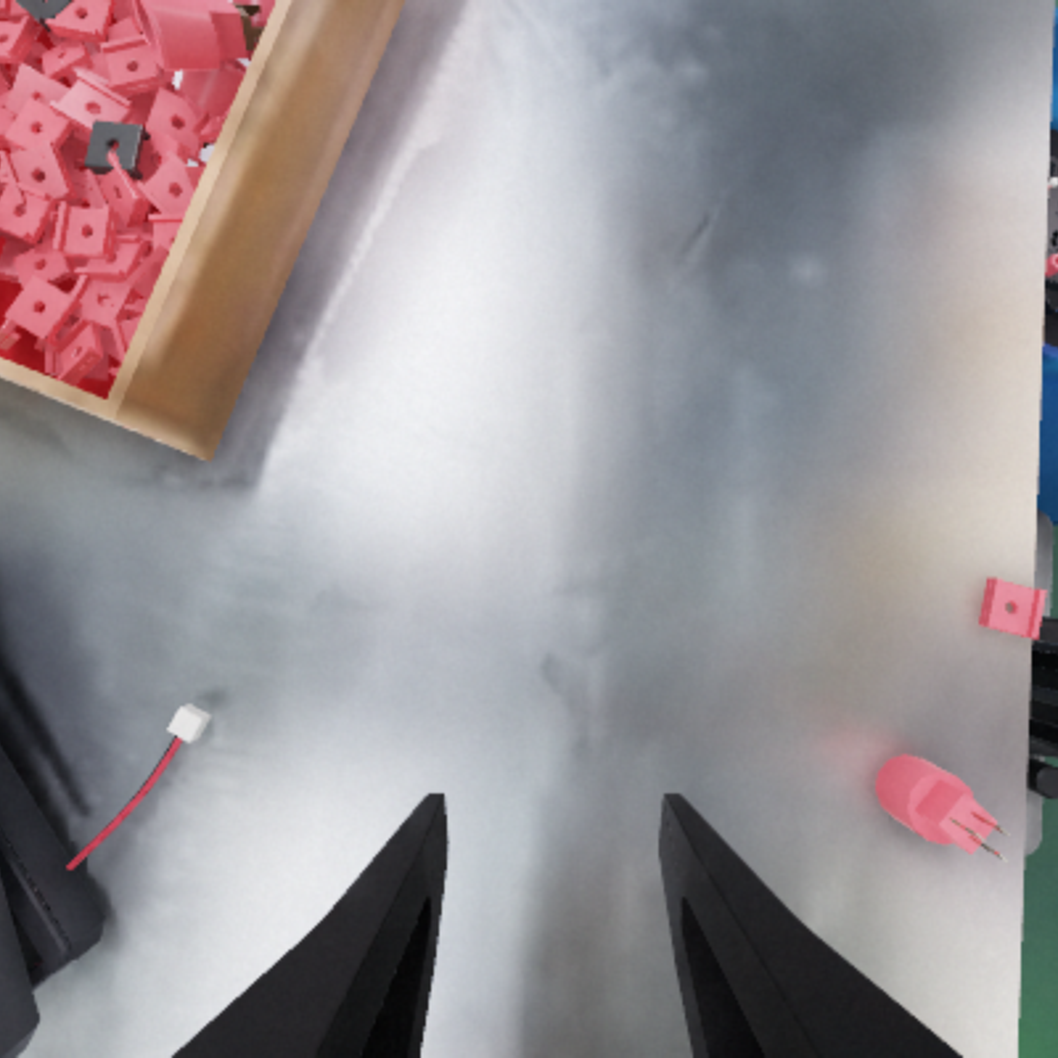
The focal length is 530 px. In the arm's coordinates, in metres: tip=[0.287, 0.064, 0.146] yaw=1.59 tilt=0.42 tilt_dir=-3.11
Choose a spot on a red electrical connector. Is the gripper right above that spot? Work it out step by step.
Red electrical connector: at (950, 805)
Where the gripper would land: (550, 734)
Gap right in the picture ≈ 0.093 m
Gap up in the picture ≈ -0.010 m
Picture right, in the arm's axes = (cos(yaw), sin(yaw)) = (cos(1.59), sin(1.59)) = (-0.019, 1.000)
Picture up, in the arm's axes = (-sin(yaw), cos(yaw)) = (-1.000, -0.019)
Move = gap right × picture right + gap up × picture up = 0.093 × (-0.019, 1.000) + (-0.010) × (-1.000, -0.019) = (0.008, 0.093) m
New position = tip + move = (0.287, 0.064) + (0.008, 0.093) = (0.295, 0.157) m
Distance to move = √(0.008² + 0.093²) = 0.093 m
Lined up (within 0.02 m)? 0.093 ≥ 0.02, so no
